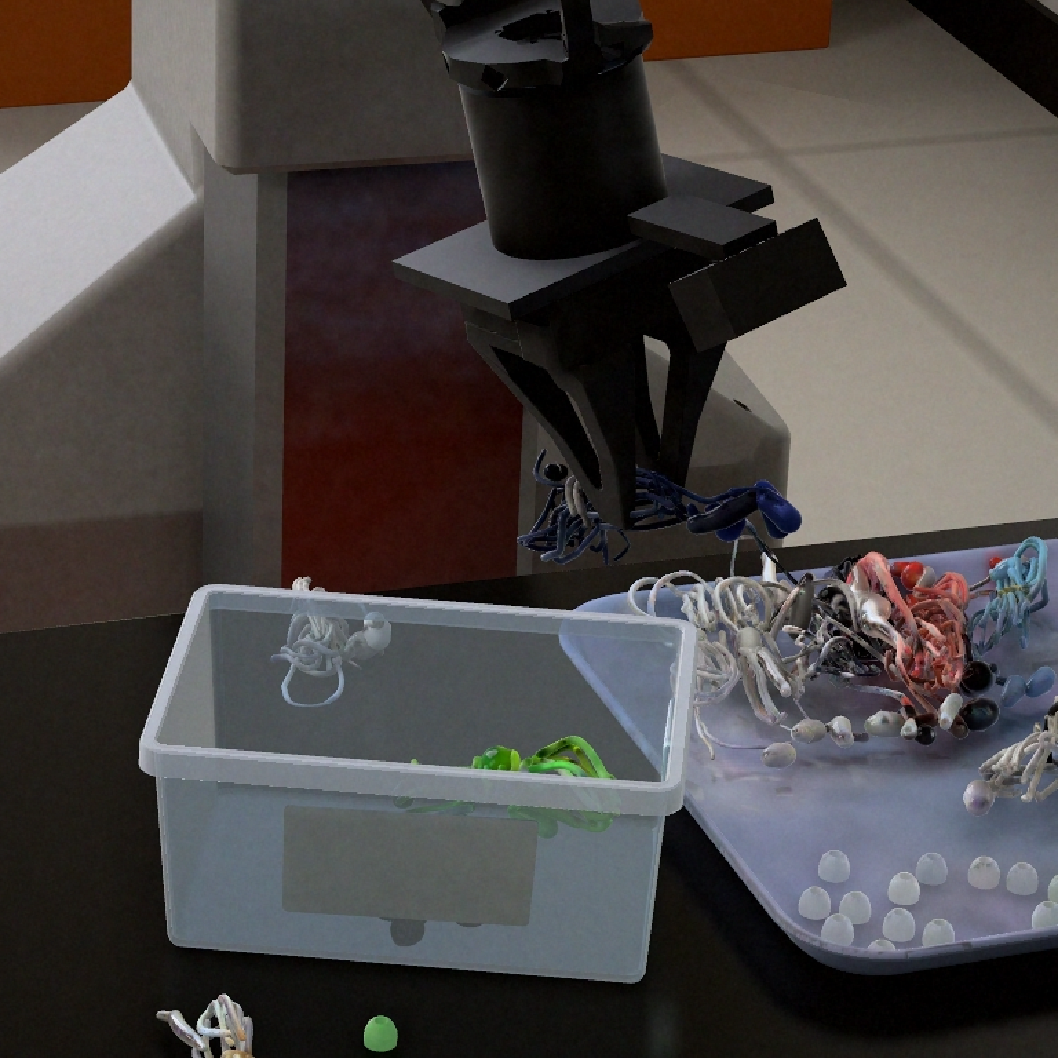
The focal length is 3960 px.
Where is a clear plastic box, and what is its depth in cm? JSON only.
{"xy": [566, 885], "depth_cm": 124.7}
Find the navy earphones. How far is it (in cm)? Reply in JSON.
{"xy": [719, 521], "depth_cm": 125.1}
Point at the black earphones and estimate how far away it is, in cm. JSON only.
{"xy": [973, 686], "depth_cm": 142.1}
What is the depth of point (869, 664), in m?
1.467
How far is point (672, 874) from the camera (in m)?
1.329
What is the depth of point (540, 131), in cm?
119.6
